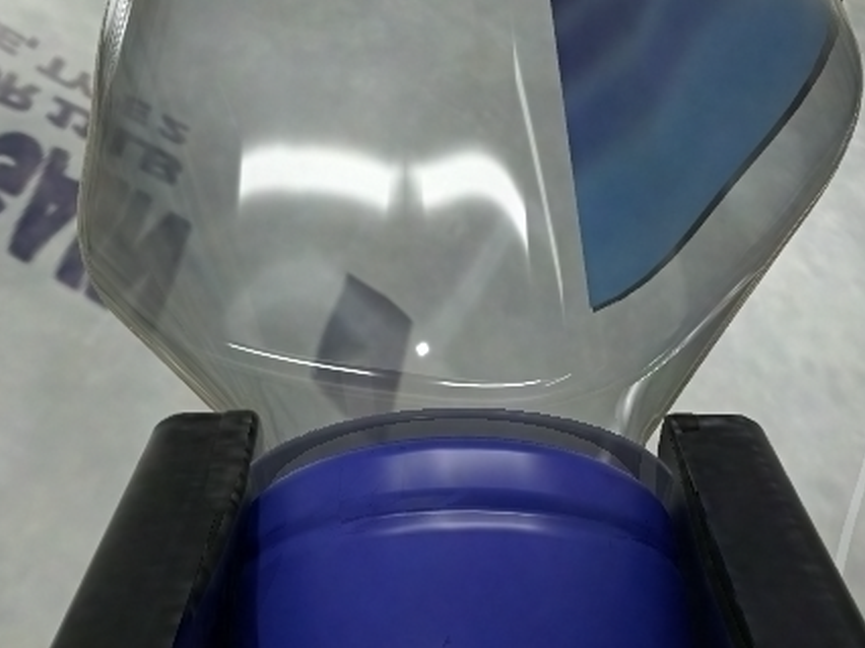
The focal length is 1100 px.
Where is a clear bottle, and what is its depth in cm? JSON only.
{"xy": [472, 92], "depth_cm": 7.1}
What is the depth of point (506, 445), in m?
0.065
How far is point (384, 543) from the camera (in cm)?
6.1
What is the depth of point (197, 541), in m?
0.061
